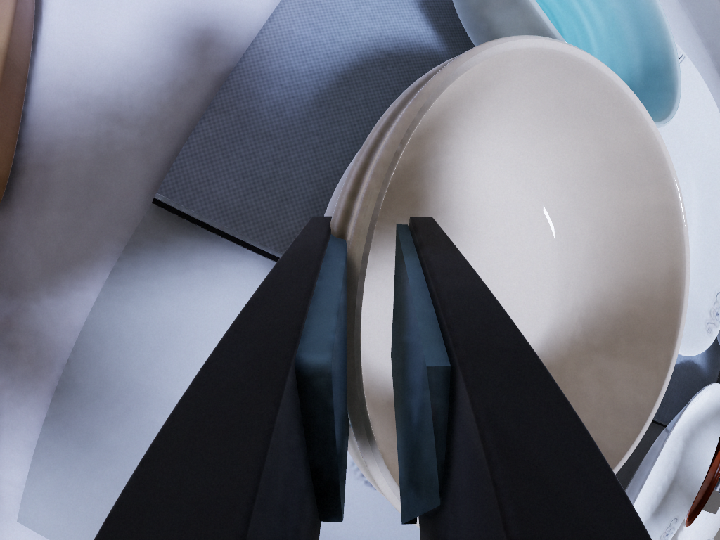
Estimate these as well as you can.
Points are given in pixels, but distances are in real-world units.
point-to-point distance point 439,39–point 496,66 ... 0.074 m
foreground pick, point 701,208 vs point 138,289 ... Point 138,289
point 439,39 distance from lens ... 0.126 m
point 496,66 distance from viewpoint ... 0.069 m
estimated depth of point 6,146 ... 0.075 m
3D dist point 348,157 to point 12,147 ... 0.118 m
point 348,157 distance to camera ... 0.118 m
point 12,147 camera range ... 0.079 m
